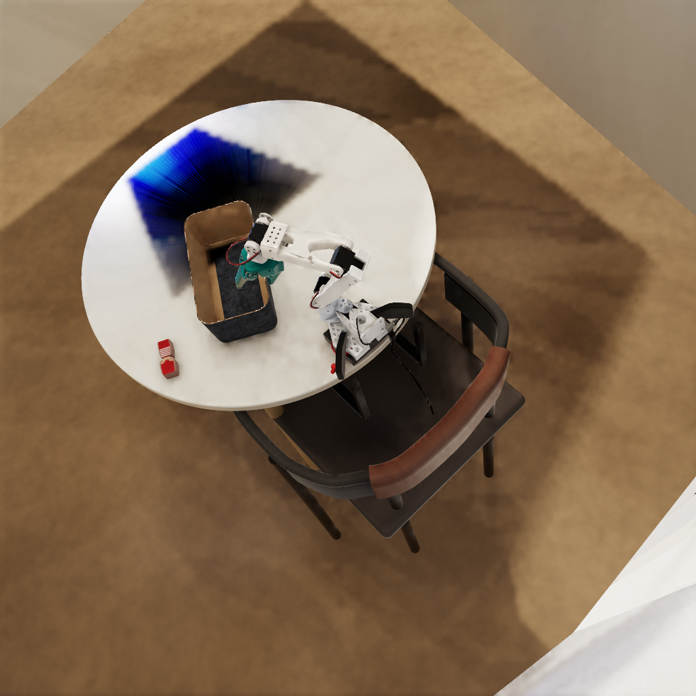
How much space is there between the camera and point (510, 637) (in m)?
1.660

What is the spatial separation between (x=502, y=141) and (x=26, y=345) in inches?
68.10

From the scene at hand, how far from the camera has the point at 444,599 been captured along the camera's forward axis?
5.645 feet

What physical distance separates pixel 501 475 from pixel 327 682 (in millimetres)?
683

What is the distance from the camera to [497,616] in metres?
1.684

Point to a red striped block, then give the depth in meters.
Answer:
[167, 349], 1.276 meters

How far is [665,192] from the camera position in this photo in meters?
2.129

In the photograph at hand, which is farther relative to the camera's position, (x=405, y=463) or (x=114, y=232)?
(x=114, y=232)

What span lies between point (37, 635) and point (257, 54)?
2158mm

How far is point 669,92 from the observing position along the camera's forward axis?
1.886 metres

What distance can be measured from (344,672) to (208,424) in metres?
0.782

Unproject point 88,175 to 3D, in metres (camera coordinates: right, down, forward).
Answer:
(-0.967, -0.643, 2.542)

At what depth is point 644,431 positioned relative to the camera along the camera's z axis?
1823 millimetres

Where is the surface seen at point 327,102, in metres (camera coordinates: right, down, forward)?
(-0.076, -0.903, 2.513)

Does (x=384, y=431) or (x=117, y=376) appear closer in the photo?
(x=384, y=431)

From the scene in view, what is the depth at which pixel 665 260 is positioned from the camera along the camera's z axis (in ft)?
6.654

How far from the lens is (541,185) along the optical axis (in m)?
2.210

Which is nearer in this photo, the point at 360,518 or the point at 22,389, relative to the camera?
the point at 360,518
